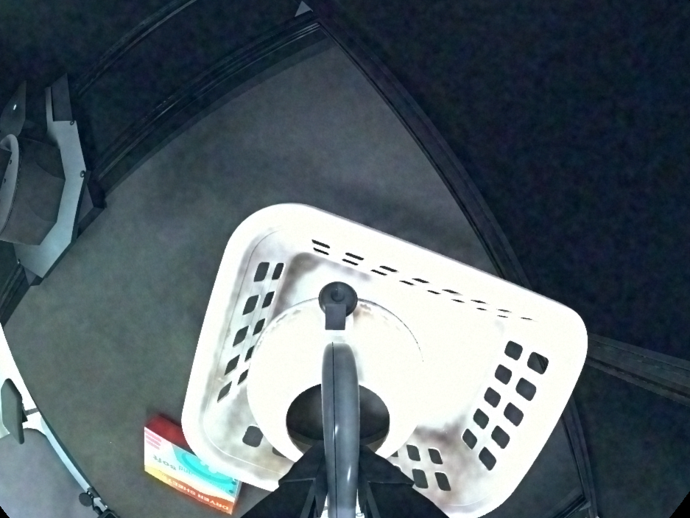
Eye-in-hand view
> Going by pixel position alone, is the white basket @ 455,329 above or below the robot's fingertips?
Above.
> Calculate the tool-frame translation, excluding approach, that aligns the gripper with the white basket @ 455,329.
Right: 11.2 cm and up: 1.3 cm.
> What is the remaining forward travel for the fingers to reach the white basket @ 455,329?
Approximately 15.9 cm.
